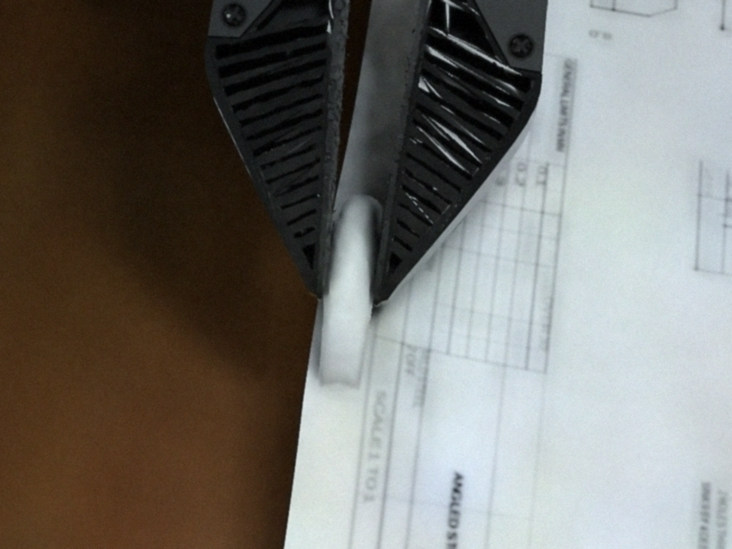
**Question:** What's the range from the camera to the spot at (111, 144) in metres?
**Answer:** 0.514 meters

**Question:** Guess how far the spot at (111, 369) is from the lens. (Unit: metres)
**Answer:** 0.485 meters

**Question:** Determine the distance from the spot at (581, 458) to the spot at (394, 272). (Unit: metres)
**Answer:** 0.054 meters

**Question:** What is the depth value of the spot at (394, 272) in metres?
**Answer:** 0.447 meters

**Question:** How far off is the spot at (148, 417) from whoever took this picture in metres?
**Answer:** 0.479 meters

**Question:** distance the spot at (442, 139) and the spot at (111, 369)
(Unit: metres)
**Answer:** 0.092 meters

